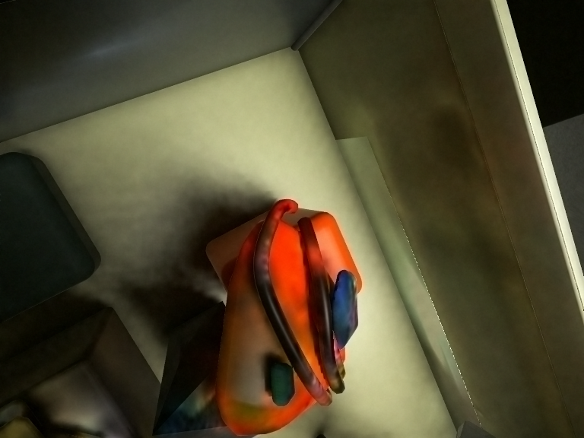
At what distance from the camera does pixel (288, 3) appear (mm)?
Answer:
It's about 194 millimeters away.
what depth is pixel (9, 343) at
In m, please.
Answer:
Roughly 0.242 meters from the viewpoint.
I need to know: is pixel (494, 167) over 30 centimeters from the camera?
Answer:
No
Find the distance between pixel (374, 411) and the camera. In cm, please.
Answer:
Approximately 34.2 centimeters.
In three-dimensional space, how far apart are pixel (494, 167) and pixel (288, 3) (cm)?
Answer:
Looks like 13.6 centimeters.
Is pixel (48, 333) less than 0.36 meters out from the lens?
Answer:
Yes
